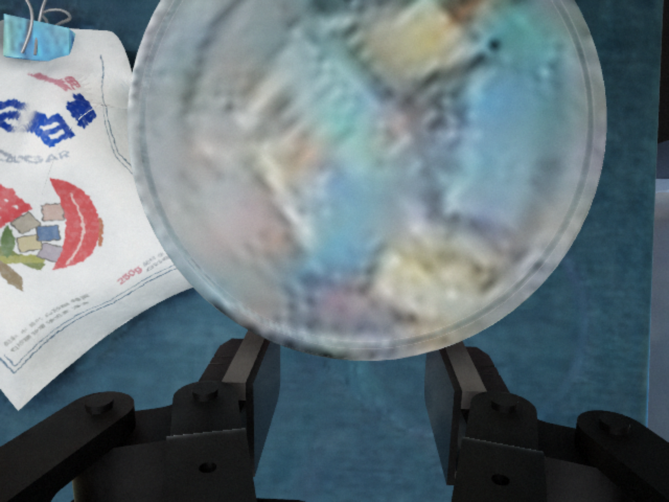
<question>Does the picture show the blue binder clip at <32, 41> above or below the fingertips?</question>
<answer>The blue binder clip at <32, 41> appears above the fingertips in the picture.</answer>
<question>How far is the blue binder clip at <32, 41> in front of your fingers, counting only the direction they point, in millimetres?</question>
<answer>That'd be 141 millimetres.</answer>
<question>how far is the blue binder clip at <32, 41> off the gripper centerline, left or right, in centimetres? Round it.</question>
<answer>15 centimetres to the left or so.</answer>
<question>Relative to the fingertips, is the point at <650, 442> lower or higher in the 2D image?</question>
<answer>In the 2D image, the point at <650, 442> appears lower than the fingertips.</answer>
